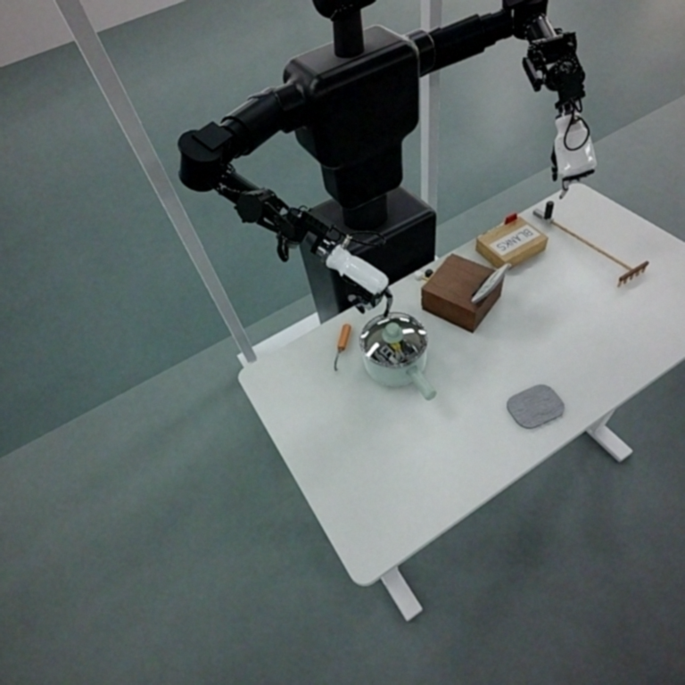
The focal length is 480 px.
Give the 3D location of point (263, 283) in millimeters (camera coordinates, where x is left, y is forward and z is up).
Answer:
(434, 2622, 326)

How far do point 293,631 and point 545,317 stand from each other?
1.315 meters

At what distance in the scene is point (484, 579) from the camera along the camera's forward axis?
1636 millimetres

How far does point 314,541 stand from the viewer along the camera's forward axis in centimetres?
178.4

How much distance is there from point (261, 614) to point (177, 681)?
0.329 m

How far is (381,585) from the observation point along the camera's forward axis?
1668 millimetres

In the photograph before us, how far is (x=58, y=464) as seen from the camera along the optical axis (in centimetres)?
212.8

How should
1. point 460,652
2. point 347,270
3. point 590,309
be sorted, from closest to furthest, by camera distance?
point 347,270
point 590,309
point 460,652

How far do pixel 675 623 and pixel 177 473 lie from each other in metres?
1.848

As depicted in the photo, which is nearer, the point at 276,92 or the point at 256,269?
the point at 276,92

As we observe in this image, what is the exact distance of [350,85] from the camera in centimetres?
108.6

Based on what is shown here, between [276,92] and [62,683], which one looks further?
[62,683]

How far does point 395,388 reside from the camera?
114.7 cm

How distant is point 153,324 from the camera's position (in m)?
2.553

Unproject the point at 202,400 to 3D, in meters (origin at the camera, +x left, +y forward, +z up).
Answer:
(0.650, 2.222, -0.272)

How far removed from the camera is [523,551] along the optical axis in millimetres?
1670

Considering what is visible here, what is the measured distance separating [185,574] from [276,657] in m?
0.451
